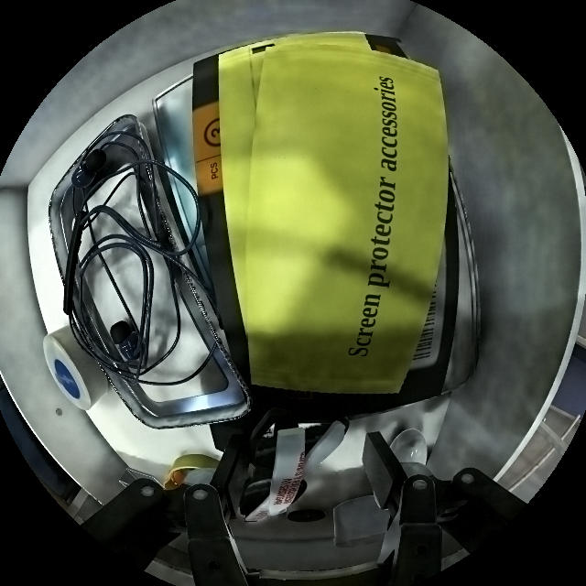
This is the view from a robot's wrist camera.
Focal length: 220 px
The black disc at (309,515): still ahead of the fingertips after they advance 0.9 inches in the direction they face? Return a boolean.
True
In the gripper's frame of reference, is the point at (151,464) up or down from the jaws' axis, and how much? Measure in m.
0.074 meters down.
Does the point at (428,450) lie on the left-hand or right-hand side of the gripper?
Right.
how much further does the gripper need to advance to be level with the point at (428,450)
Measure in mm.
17 millimeters.
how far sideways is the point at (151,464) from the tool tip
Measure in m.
0.133 meters to the left.
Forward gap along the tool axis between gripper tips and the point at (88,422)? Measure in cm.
1.8 centimeters.
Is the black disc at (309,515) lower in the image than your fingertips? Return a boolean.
True.
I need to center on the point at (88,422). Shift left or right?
Left.
